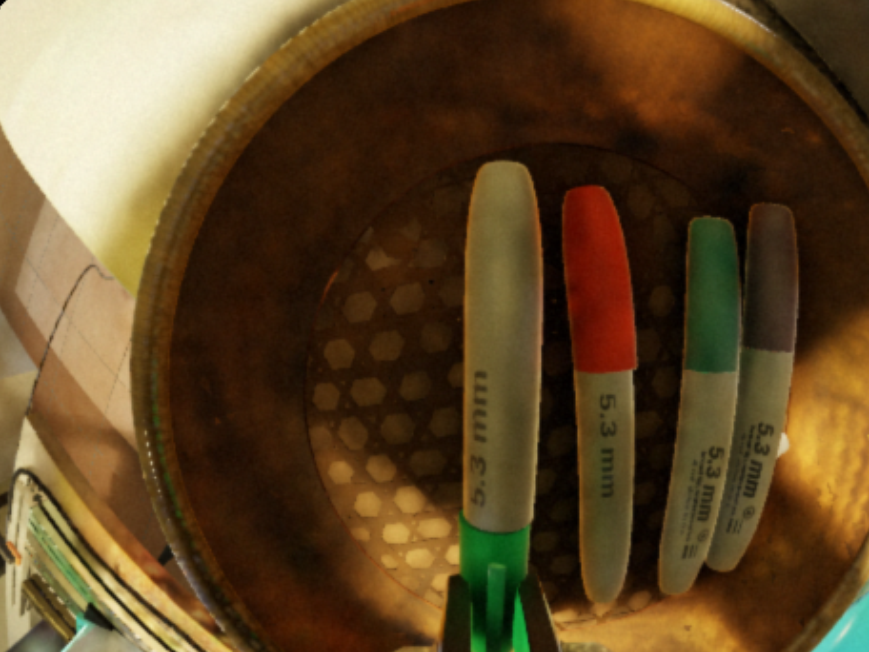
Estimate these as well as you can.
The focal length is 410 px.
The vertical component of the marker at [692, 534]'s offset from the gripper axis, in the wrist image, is 0.008 meters up.
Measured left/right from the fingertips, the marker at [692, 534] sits 0.069 meters right.
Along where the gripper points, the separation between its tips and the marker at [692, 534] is 0.015 meters.
